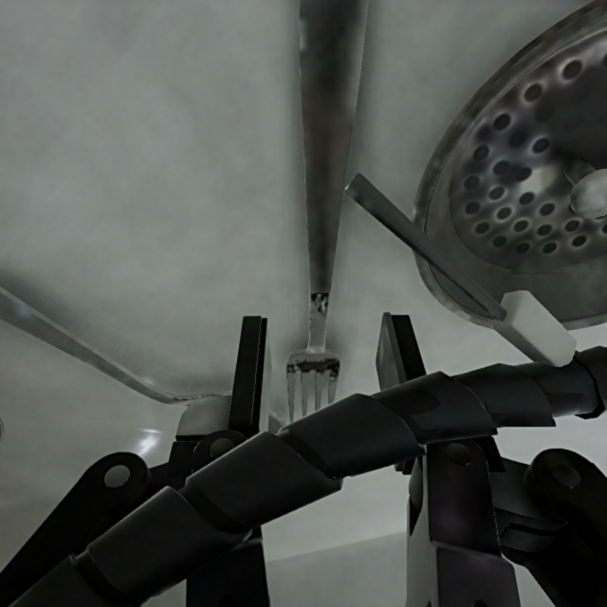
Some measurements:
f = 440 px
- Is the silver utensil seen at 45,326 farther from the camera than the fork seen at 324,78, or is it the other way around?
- The silver utensil
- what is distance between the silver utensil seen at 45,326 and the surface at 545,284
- Around 15.8 cm
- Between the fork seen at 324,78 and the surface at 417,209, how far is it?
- Around 4.0 cm
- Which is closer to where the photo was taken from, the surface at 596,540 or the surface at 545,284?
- The surface at 596,540
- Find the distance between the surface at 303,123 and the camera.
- Around 10.8 cm
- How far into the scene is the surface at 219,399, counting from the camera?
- Around 10.4 cm
